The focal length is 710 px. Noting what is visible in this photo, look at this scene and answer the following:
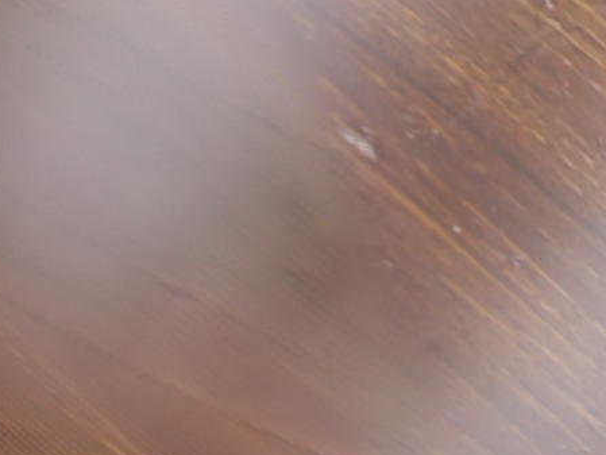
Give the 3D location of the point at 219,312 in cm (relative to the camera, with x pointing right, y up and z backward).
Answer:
(-1.9, -2.0, -16.5)

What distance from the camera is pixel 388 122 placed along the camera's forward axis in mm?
162

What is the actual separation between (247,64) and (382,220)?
48 millimetres

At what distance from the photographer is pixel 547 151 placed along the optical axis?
159 millimetres

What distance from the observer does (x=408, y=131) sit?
0.161m

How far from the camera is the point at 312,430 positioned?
0.540ft

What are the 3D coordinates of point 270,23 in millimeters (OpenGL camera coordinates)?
(-8, 48, -163)

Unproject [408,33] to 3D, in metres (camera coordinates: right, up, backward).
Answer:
(0.025, 0.045, -0.161)

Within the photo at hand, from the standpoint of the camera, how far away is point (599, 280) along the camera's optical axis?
0.522 feet

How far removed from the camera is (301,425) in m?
0.165

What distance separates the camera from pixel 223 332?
16.5 centimetres

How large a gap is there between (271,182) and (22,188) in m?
0.063

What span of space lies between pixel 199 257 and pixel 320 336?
34 millimetres

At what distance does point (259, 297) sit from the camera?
0.540ft

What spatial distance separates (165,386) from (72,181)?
0.054 meters

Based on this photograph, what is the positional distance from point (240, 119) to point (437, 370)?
2.93 inches

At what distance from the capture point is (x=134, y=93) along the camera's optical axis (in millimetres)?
165
